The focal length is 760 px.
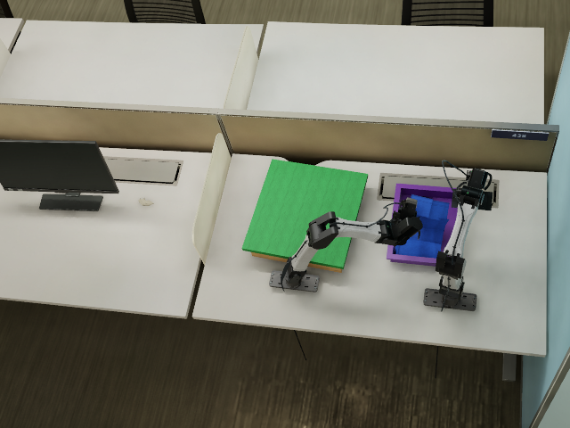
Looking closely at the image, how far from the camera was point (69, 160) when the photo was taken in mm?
3166

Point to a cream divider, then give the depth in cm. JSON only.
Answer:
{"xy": [215, 175], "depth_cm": 325.3}

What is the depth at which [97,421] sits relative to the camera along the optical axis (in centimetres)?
379.3

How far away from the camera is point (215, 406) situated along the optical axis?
12.276ft

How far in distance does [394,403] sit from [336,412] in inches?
11.08

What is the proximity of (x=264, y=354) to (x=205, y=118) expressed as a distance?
1.282m

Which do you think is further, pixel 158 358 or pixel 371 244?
pixel 158 358

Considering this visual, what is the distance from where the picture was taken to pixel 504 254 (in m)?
2.999

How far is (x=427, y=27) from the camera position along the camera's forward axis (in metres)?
3.729

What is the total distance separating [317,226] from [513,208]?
2.957ft

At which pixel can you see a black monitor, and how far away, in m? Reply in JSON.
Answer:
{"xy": [58, 167], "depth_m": 3.211}

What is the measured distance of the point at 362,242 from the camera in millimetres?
3120

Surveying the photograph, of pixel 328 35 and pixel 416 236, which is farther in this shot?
pixel 328 35

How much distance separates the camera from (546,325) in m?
2.832

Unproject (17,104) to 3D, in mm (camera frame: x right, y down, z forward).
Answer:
(-1216, -496, 3449)

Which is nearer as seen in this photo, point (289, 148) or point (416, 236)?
point (416, 236)

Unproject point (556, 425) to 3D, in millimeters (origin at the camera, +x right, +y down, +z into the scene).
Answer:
(1082, 844, 2999)

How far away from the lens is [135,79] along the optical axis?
387.8 cm

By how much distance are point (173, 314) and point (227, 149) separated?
0.794 m
